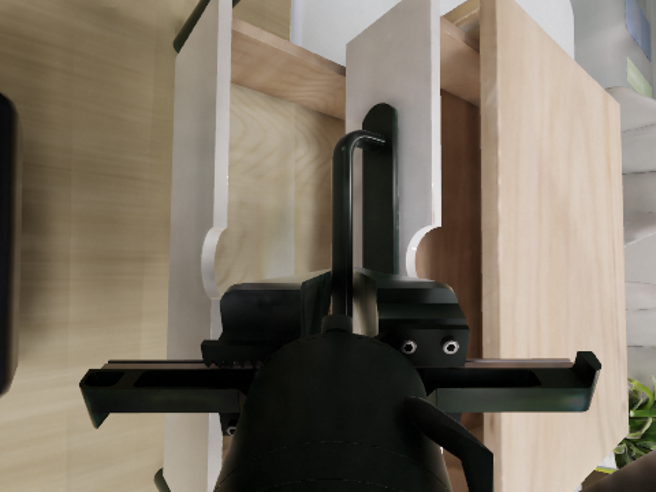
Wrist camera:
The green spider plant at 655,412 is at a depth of 52.1 cm.
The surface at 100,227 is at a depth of 91.4 cm.
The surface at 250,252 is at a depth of 30.1 cm.
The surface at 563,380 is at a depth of 11.4 cm.
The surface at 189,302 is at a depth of 23.6 cm.
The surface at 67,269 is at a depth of 87.4 cm.
